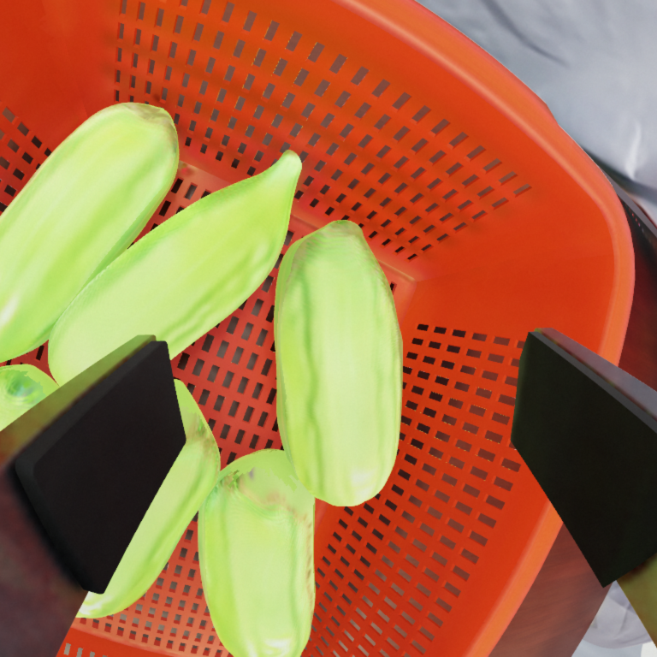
Operator: What's the lateral misalignment of the point at <217, 145> relative to the jaws?
A: left: 2 in B: right: 2 in
Robot: A: left: 2 in
Operator: You're looking through the wrist camera. How would you move to aim straight at the red plastic basket @ <56, 56>?
A: right: 4 in and down: 4 in B: left: 4 in and down: 4 in C: left: 4 in and up: 4 in D: right: 4 in and up: 4 in
Robot: C: left: 4 in and up: 4 in
Operator: Tell me how the hand must move, in its own frame, to be at the point at <385, 514>.
A: right: 1 in, down: 4 in and forward: 2 in B: right: 1 in, up: 4 in and forward: 2 in
Robot: A: right: 1 in, down: 4 in and forward: 2 in
Operator: What distance along the pointing axis separates the jaws from the red plastic basket @ <56, 56>?
Robot: 2 in
